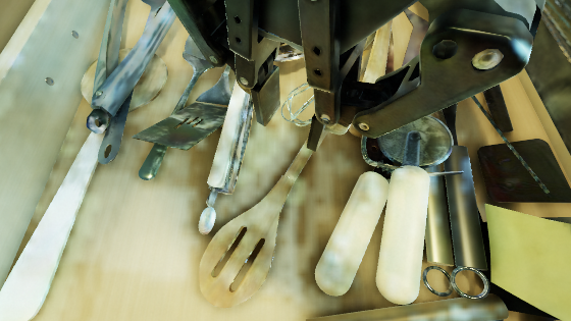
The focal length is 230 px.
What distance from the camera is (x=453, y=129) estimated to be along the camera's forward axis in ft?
0.74

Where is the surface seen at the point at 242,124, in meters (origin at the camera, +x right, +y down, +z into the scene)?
(-0.043, -0.034, 0.227)

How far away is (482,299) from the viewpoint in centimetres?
16.8

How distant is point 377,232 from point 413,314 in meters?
0.06

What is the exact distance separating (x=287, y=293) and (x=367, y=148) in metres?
0.15

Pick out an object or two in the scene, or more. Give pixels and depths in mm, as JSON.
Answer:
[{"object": "cream handled utensil", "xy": [354, 235], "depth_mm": 190}, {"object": "wooden slotted spoon", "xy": [223, 295], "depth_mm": 177}]

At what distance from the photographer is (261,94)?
0.14 m

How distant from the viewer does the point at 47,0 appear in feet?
0.79

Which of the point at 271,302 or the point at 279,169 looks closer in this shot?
the point at 271,302

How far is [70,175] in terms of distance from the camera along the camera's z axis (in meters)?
0.23

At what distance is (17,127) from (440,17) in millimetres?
324

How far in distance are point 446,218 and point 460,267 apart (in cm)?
3.8

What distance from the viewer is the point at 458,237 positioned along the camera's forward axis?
18.4 centimetres

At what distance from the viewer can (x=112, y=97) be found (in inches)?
9.47

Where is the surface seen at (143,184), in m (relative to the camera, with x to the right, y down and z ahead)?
(-0.145, 0.025, 0.226)

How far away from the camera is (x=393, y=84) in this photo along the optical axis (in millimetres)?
107

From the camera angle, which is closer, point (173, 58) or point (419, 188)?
point (419, 188)

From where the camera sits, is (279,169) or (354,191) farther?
(279,169)
